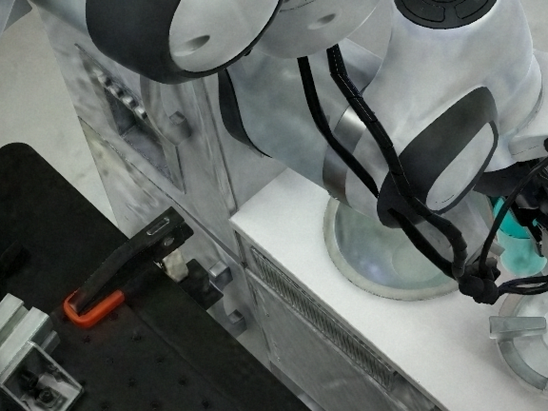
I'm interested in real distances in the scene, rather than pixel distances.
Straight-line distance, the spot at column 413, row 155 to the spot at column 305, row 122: 0.08m.
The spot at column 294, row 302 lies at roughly 1.67m from the camera.
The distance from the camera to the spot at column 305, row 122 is 1.19m.
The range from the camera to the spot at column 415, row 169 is 1.16m.
